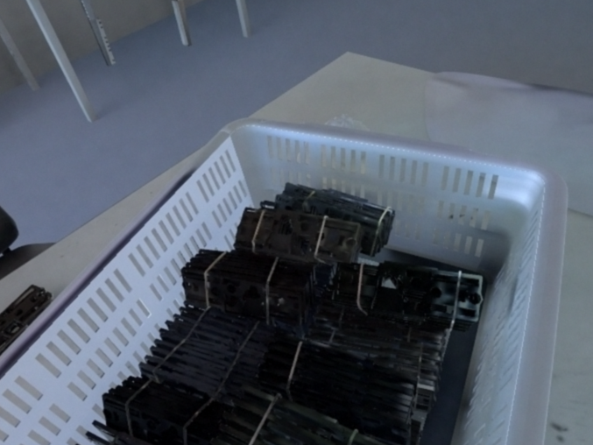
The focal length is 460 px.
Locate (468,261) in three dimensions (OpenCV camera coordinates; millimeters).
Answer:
(196, 45, 526)

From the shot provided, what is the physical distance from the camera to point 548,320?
320mm

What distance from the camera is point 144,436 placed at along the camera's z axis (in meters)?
0.395

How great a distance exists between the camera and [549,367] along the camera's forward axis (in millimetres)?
298

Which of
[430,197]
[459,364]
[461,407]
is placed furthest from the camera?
[430,197]

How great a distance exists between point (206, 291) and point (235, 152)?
0.188 metres

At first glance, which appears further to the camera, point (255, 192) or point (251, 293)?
point (255, 192)

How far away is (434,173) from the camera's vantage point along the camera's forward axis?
1.600 ft

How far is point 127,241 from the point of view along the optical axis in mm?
435

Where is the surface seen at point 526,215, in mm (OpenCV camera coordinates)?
(225, -7, 450)

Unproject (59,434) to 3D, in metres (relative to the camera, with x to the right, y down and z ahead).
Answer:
(-0.201, 0.179, 0.390)

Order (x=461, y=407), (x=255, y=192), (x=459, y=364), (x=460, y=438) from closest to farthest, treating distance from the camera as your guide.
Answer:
(x=460, y=438)
(x=461, y=407)
(x=459, y=364)
(x=255, y=192)

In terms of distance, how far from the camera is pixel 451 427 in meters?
0.404

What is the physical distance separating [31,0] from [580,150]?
225.7 cm

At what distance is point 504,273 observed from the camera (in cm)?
45.8

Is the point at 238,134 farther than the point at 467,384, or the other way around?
the point at 238,134

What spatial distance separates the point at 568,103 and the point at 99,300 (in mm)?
699

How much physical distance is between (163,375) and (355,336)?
0.178 m

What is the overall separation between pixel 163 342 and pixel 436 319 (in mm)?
259

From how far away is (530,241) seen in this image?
401 mm

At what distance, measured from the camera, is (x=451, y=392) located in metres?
0.427

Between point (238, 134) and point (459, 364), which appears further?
point (238, 134)

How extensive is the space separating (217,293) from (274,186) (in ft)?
0.634
